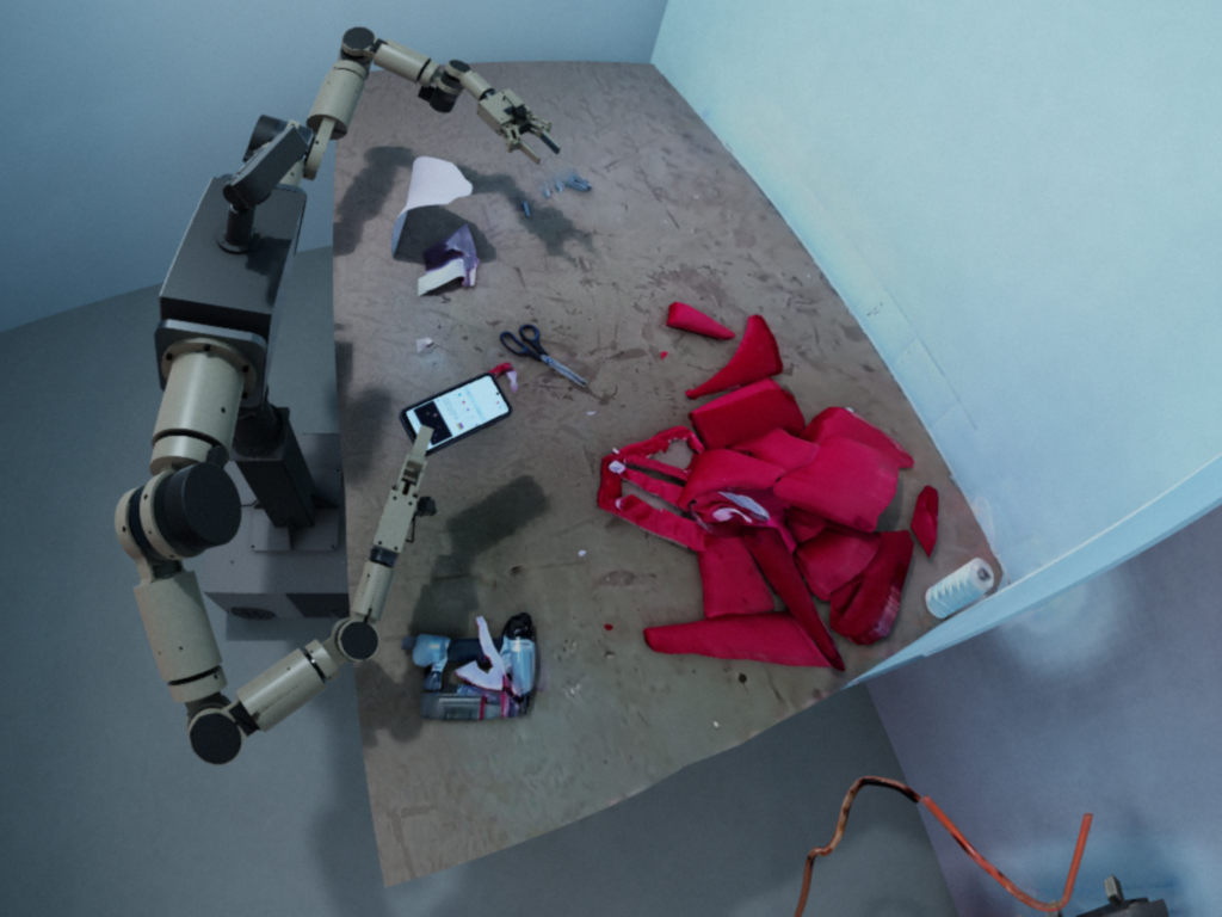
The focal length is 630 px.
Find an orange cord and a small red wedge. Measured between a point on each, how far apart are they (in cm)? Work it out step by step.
Orange cord: pixel (957, 836), depth: about 87.8 cm
Small red wedge: pixel (691, 320), depth: about 146.6 cm
Difference in the image plane: about 109.2 cm
Depth difference = 146.6 - 87.8 = 58.8 cm
Straight-line distance = sqrt(difference in the image plane^2 + depth difference^2) = sqrt(109.2^2 + 58.8^2) = 124.0 cm
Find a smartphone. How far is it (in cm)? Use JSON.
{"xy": [455, 405], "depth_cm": 94.9}
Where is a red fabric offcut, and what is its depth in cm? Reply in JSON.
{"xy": [636, 514], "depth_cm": 119.3}
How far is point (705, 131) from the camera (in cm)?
199.1
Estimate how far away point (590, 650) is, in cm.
104.7
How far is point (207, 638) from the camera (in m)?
0.719
